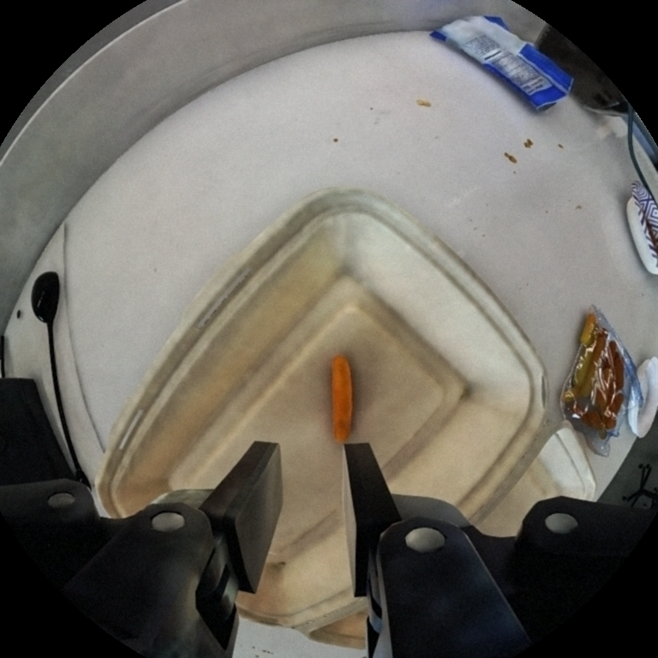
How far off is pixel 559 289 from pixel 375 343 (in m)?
0.157

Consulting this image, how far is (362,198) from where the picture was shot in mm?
99

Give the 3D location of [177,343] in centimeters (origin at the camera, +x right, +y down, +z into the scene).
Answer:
(-6.3, 0.6, 9.6)

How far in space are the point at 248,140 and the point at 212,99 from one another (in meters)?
0.084

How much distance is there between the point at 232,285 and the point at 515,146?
26.4cm

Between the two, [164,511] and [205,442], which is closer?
[164,511]

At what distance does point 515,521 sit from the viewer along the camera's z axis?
12.4 cm

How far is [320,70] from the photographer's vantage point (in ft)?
0.502

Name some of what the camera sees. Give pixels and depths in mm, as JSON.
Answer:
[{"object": "black spoon", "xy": [47, 282], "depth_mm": 129}]

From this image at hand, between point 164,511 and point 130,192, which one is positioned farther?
point 130,192

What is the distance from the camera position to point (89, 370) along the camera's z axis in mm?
140

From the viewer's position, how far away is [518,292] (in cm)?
14.2

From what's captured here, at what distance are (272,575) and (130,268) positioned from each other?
24.4cm

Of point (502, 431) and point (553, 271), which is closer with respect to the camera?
point (502, 431)

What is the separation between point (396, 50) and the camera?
0.156 meters

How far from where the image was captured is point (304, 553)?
0.130 m

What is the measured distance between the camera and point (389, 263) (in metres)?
0.118

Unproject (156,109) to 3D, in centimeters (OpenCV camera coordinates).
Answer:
(-15.5, -19.7, 13.4)
